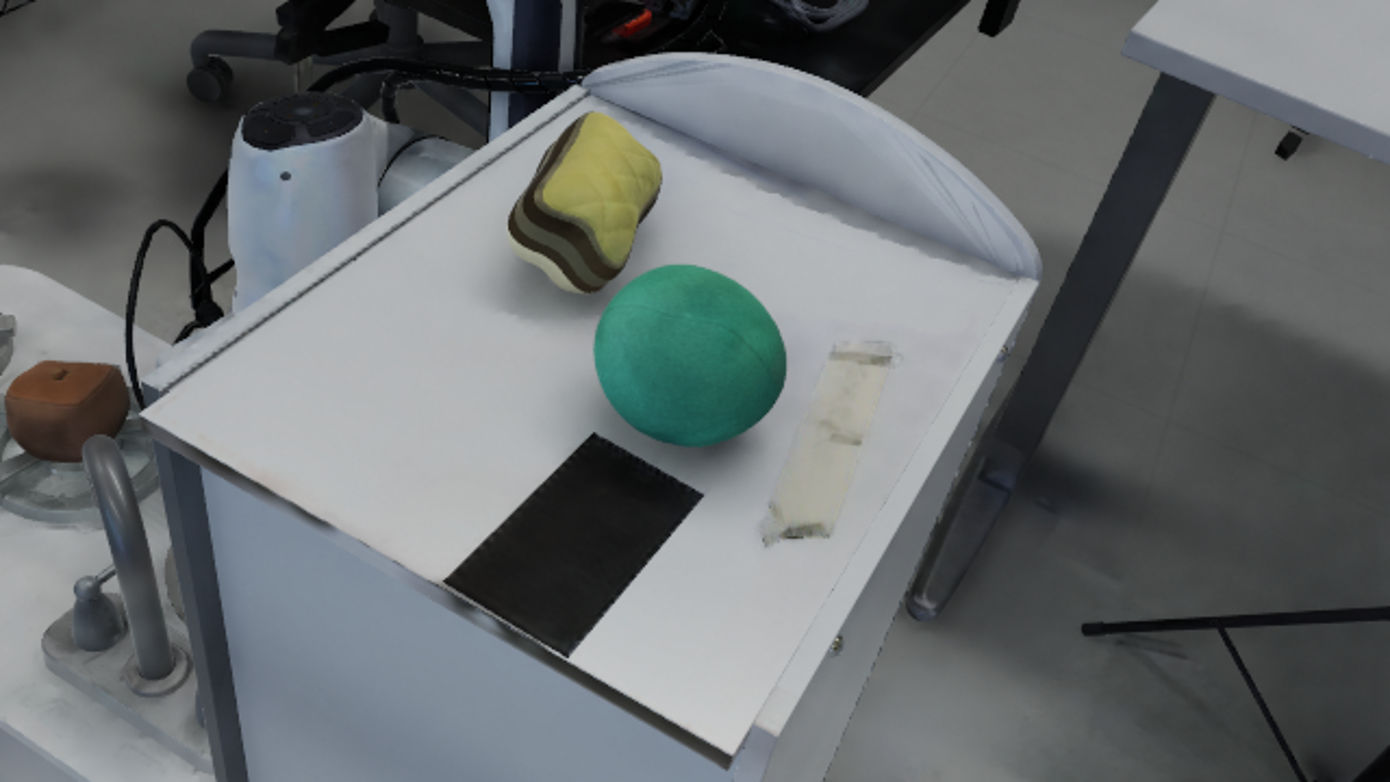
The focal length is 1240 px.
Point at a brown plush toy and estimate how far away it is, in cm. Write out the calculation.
Position in the image: (94, 396)
Edge pixels: (67, 360), (67, 462)
Apparent size = 462 − 360 = 102 px
Physical size ≈ 7.3 cm
Distance = focal length × physical size / apparent size = 1240 × 7.3 / 102 = 88.7 cm
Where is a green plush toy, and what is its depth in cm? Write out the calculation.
Position in the image: (689, 385)
Edge pixels: (620, 289), (756, 425)
Apparent size = √((756 − 620)² + (425 − 289)²) = 192 px
Physical size ≈ 6.9 cm
Distance = focal length × physical size / apparent size = 1240 × 6.9 / 192 = 44.6 cm
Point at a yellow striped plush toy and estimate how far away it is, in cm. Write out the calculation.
Position in the image: (585, 172)
Edge pixels: (536, 173), (635, 231)
Apparent size = √((635 − 536)² + (231 − 173)²) = 115 px
Physical size ≈ 4.7 cm
Distance = focal length × physical size / apparent size = 1240 × 4.7 / 115 = 50.7 cm
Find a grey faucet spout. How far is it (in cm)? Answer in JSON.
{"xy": [133, 550], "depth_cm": 68.3}
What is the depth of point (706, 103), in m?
0.61
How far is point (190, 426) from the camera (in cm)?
43.2
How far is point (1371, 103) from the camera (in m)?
1.03
